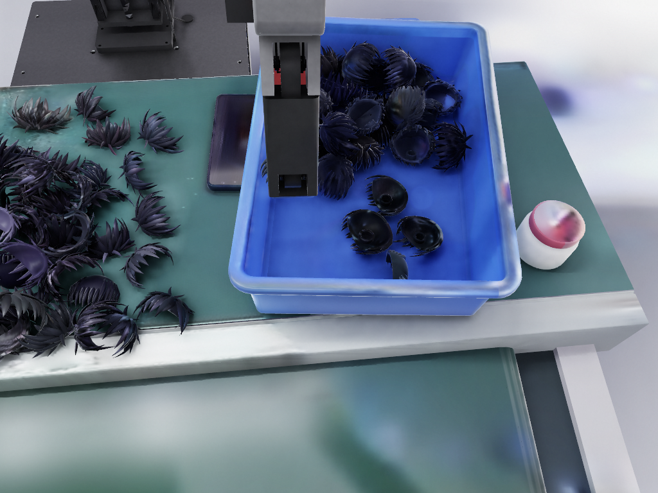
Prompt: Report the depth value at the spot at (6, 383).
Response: 530mm

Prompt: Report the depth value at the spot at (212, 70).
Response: 1166mm

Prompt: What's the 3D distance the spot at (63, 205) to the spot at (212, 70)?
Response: 653mm

